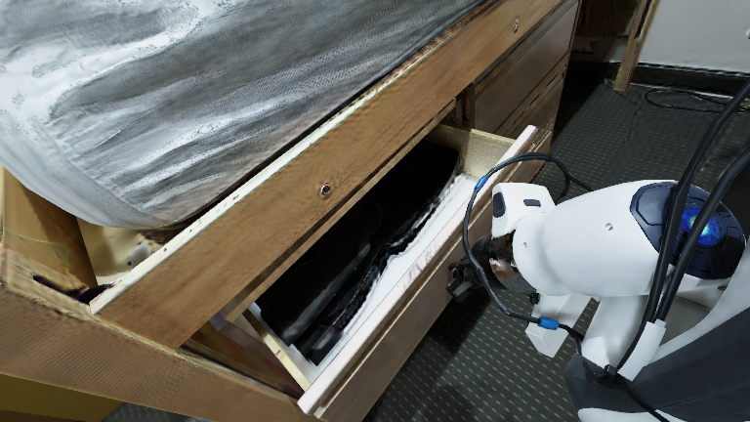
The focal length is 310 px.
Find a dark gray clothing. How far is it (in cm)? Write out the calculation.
Location: (324, 269)
Edges: (272, 331), (380, 206)
Apparent size = sqrt((380 - 272)^2 + (331 - 206)^2) = 165 px
Physical size: about 29.8 cm
Distance = focal length * physical size / apparent size = 310 * 29.8 / 165 = 56.0 cm
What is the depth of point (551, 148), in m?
1.537
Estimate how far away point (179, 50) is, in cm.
25.3
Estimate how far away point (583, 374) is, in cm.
24.0
